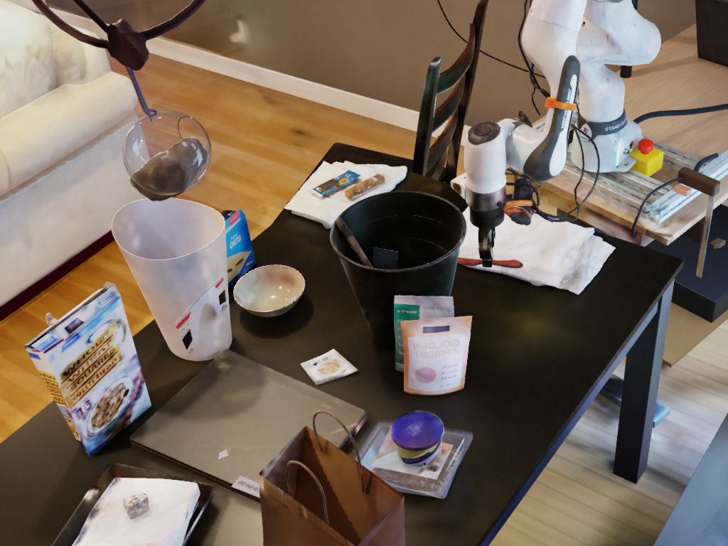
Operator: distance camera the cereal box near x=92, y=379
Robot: About 6.0 ft
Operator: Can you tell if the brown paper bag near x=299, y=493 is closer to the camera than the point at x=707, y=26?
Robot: Yes
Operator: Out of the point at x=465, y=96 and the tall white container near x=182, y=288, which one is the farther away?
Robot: The point at x=465, y=96
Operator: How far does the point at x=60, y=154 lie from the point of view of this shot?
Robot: About 11.0 ft
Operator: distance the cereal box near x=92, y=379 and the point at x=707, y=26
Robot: About 6.8 ft
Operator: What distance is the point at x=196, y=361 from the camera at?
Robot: About 6.9 ft
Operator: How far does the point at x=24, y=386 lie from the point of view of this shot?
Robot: About 10.4 ft
